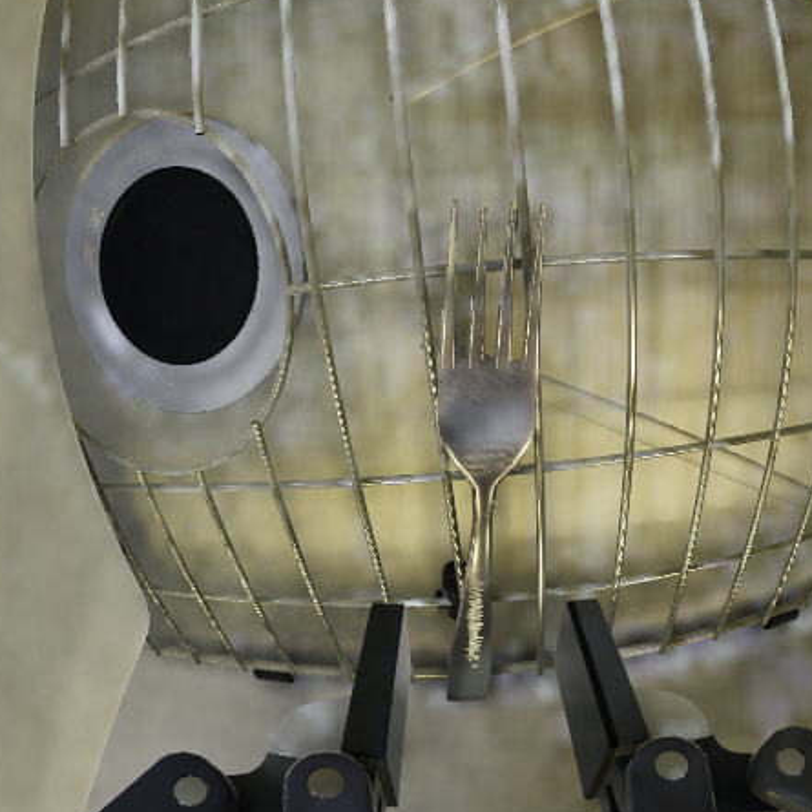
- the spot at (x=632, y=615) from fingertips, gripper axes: right 3 in, down 3 in, forward 3 in
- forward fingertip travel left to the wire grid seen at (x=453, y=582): 2 in
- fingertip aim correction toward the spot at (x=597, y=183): right 1 in, up 4 in
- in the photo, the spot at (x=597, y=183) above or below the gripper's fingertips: above
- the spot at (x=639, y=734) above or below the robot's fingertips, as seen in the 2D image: below
